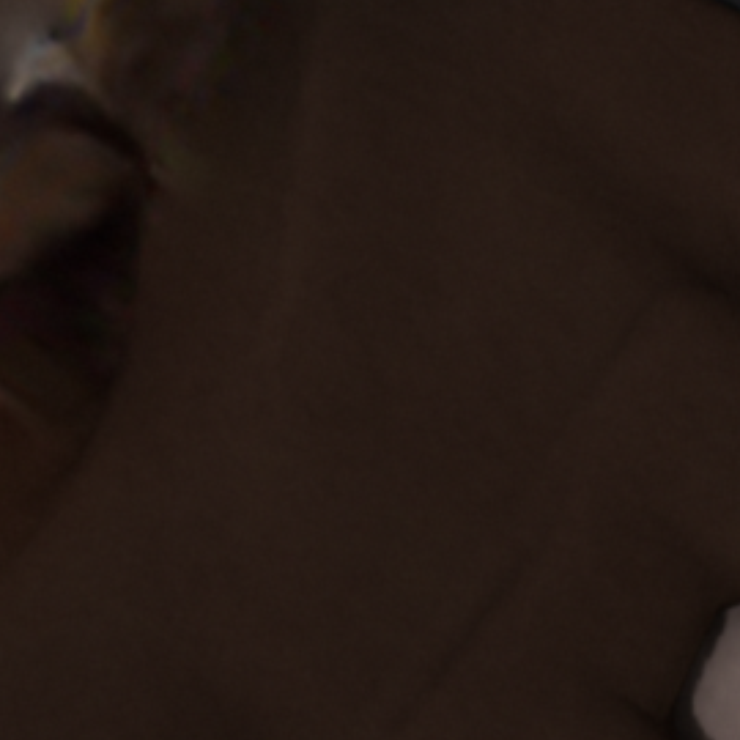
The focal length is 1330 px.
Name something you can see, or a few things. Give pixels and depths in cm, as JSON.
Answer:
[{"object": "brown garment", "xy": [256, 407], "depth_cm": 34.4}]

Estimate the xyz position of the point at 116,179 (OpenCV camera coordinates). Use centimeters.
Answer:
(-6.7, -5.1, 36.6)

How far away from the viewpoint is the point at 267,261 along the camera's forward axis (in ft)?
1.146

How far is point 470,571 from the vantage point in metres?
0.340

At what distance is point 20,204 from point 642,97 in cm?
16.7

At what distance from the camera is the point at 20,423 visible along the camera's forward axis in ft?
1.168

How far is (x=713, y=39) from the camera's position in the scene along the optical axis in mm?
350

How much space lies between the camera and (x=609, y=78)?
1.147 ft

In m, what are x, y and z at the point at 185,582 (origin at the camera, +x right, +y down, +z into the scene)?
(-0.044, 0.052, 0.341)

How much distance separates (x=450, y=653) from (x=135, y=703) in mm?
76

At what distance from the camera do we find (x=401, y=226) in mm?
346

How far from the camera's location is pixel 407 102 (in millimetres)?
349

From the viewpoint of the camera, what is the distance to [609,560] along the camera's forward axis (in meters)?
0.334
